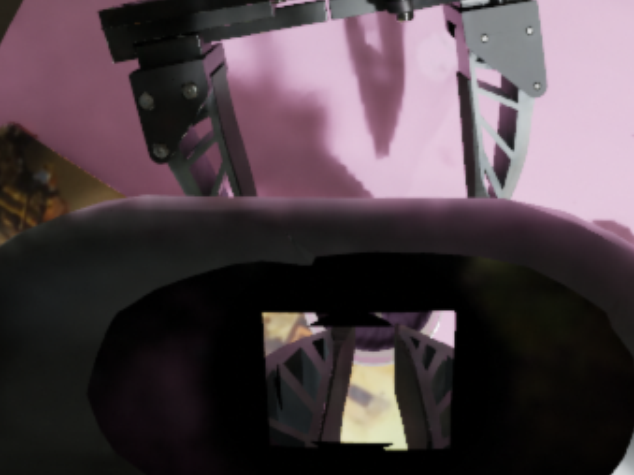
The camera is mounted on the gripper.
The scene depth at the surface at (x=492, y=227) is 2 cm.
Taking depth into account, the surface at (x=492, y=227) and the surface at (x=204, y=384) are 4 cm apart.
Along the camera's viewing axis, the surface at (x=567, y=255) is 2 cm out.
